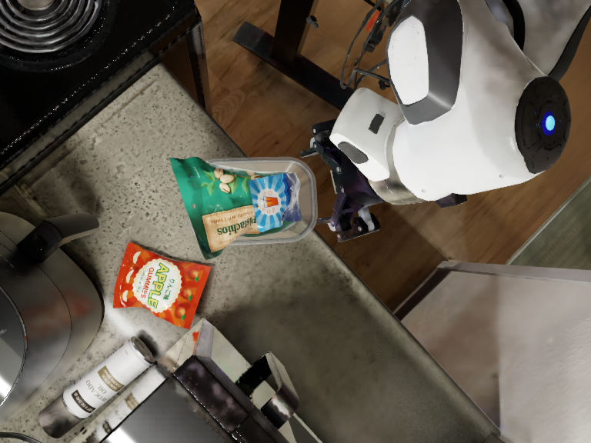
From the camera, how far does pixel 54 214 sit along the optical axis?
2.541ft

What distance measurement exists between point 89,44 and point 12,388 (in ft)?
1.636

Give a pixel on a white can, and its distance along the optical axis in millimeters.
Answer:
(118,371), 727 millimeters

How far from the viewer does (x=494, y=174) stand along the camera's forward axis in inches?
15.22

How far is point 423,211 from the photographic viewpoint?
1771 mm

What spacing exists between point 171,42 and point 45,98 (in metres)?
0.209

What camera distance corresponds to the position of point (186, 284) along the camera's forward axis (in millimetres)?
771

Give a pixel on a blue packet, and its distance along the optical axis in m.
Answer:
(272, 198), 0.741 m

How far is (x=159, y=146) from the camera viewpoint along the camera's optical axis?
2.630 ft

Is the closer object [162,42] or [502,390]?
[162,42]

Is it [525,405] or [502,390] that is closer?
[525,405]

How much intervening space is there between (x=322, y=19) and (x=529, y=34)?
4.750ft

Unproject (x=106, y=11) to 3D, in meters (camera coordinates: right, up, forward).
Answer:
(-0.288, 0.320, 0.753)

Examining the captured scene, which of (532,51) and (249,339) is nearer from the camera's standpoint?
(532,51)

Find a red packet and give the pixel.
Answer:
(151, 284)

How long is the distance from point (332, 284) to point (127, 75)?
1.539 ft

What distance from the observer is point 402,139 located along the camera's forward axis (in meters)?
0.455

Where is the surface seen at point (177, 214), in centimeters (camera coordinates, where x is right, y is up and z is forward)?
(-19.2, 1.1, 80.1)

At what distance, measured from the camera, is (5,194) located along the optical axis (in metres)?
0.765

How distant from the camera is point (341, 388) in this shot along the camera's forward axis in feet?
2.713
